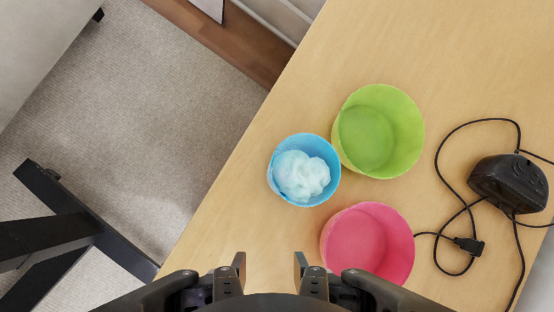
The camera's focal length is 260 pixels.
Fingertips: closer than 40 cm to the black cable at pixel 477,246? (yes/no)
yes

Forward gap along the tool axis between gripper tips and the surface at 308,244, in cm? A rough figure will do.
16 cm

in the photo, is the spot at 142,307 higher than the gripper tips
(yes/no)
no

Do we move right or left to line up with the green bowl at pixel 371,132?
right

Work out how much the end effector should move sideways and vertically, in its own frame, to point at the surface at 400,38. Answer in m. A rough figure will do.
right by 0.19 m, up by 0.27 m

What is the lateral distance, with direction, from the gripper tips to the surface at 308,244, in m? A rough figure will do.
right by 0.05 m

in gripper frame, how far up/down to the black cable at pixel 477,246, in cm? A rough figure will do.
down by 3 cm

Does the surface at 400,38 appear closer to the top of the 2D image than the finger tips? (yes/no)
yes

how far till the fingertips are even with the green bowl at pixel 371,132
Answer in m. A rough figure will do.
0.18 m

